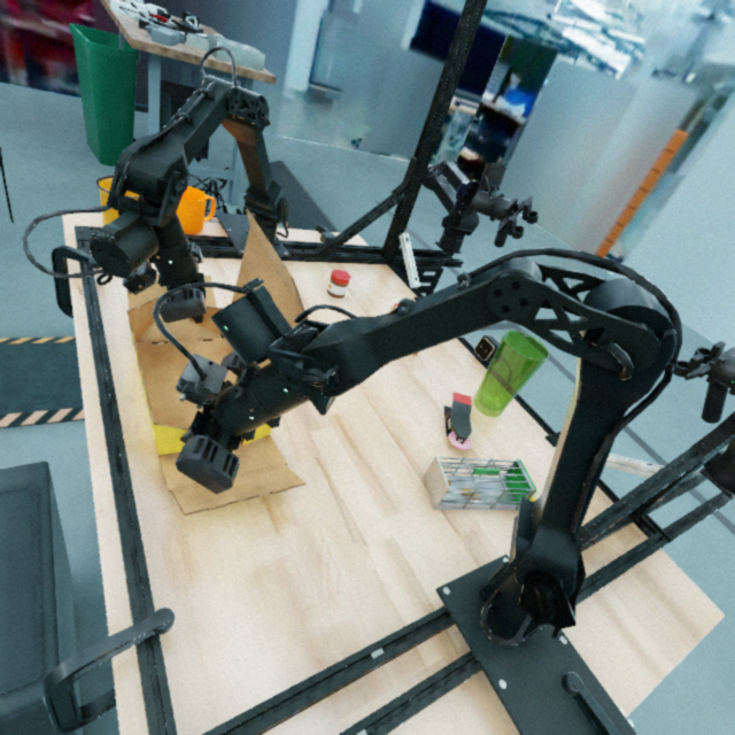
How far is the green clear cup at [513, 357] away from the cage at [517, 473]? Tell me briefly.
Straight line: 19.8 cm.

The green clear cup at [513, 357] is how far from the camera? Tell me briefly.
It's about 77.6 cm away.

Let me know the depth of point [56, 309]. Tell me briefly.
Maybe 193.0 cm.

Which of point [399, 559] and point [36, 657] is at the front, depth-wise? Tell me briefly.
Point [399, 559] is nearer.

Depth to the cage at [517, 473], please. Tell me briefly.
Its depth is about 71.5 cm.

Next: point [436, 453] or point [524, 541], which is closer to the camera? Tell me briefly.
Point [524, 541] is nearer.

Taking depth into account, what's the distance between point [36, 657] and point [285, 601]? Tell me briefly.
Approximately 47.4 cm.

